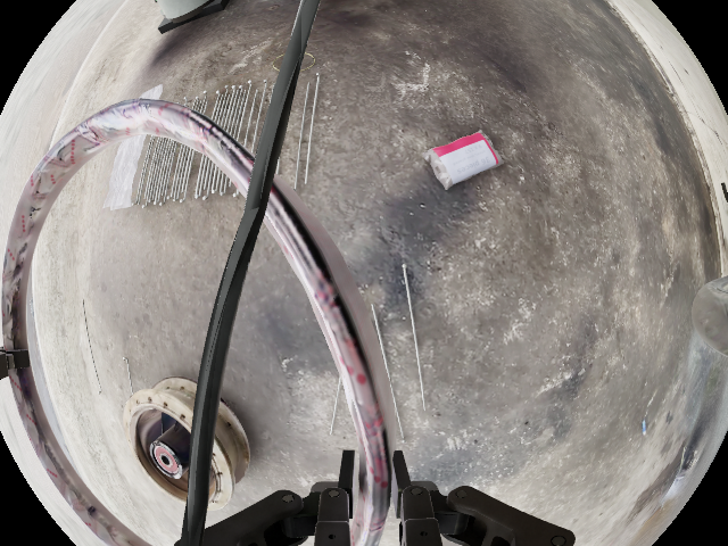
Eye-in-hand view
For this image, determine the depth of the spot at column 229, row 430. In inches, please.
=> 9.5 in
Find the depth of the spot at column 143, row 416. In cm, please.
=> 21.6 cm
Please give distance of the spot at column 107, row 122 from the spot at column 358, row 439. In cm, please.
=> 26.3 cm
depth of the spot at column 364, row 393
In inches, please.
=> 3.8 in
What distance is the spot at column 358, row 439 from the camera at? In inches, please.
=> 4.4 in
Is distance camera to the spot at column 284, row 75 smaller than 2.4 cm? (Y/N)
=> N
